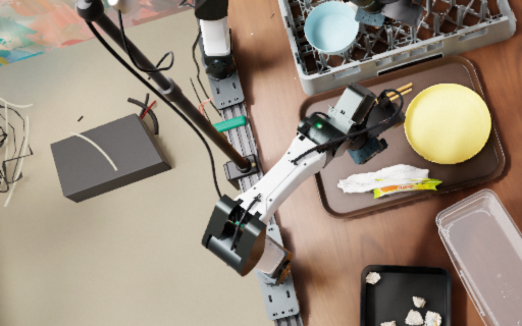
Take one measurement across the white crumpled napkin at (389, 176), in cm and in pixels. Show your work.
Physical size ~ 20.1 cm
Edges: (337, 186), (428, 170)
Size in pixels = sqrt((428 - 337)**2 + (186 - 170)**2) = 92 px
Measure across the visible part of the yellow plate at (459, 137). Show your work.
Physical size ~ 18.2 cm
Edges: (448, 83), (448, 164)
Size in pixels = 164 - 83 = 81 px
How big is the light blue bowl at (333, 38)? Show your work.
Physical size ~ 11.8 cm
Edges: (313, 46), (351, 8)
Size in pixels = sqrt((351 - 313)**2 + (46 - 8)**2) = 54 px
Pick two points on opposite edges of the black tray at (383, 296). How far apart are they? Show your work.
Physical size ~ 18.7 cm
Edges: (360, 295), (451, 295)
Size in pixels = 451 - 360 = 91 px
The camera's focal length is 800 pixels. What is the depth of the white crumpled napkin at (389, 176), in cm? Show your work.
Distance from the camera = focal length * physical size / size in pixels = 800 * 20.1 / 92 = 174.8 cm
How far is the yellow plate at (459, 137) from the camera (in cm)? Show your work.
Distance from the camera = focal length * physical size / size in pixels = 800 * 18.2 / 81 = 179.8 cm
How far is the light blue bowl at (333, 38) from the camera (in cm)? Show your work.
Distance from the camera = focal length * physical size / size in pixels = 800 * 11.8 / 54 = 174.8 cm
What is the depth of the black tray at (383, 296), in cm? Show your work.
Distance from the camera = focal length * physical size / size in pixels = 800 * 18.7 / 91 = 164.4 cm
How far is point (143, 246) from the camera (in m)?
2.635
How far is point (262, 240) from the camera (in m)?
1.327
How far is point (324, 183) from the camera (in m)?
1.782
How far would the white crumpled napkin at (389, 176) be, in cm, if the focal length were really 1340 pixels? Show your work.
Distance from the camera = focal length * physical size / size in pixels = 1340 * 20.1 / 92 = 292.8 cm
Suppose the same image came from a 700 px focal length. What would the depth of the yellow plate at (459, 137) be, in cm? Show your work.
Distance from the camera = focal length * physical size / size in pixels = 700 * 18.2 / 81 = 157.3 cm
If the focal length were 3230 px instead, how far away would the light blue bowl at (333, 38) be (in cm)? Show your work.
Distance from the camera = focal length * physical size / size in pixels = 3230 * 11.8 / 54 = 705.8 cm
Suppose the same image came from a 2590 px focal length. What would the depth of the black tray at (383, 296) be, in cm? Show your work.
Distance from the camera = focal length * physical size / size in pixels = 2590 * 18.7 / 91 = 532.2 cm
